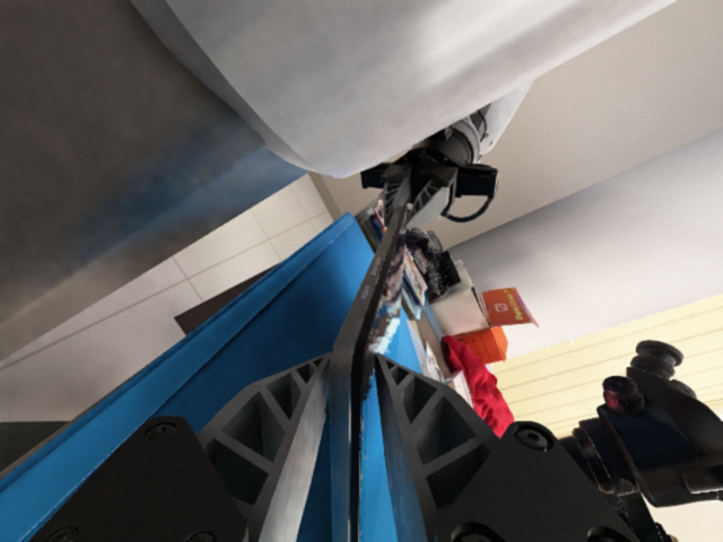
Compute the lateral displacement of the flat multicoloured package at pixel (x=410, y=273) from the center of the fingertips.
(A) left by 7.7 cm
(B) right by 7.7 cm
-> B
If the gripper were to line up with pixel (x=281, y=353), would it shift left or right?
(A) left
(B) right
-> A
Estimate the camera's range to pixel (x=281, y=353).
(A) 9.5 cm
(B) 43.3 cm
(C) 20.2 cm
-> C
Need to align with pixel (x=599, y=445): what's my horizontal and vertical correction?
(A) right by 27.6 cm; down by 22.7 cm
(B) left by 27.6 cm; up by 22.7 cm
(C) right by 27.6 cm; up by 22.7 cm
(D) left by 27.6 cm; down by 22.7 cm
-> A
Let me know the depth of the flat multicoloured package at pixel (x=410, y=273).
(A) 156.9 cm
(B) 90.3 cm
(C) 272.8 cm
(D) 51.9 cm
-> D
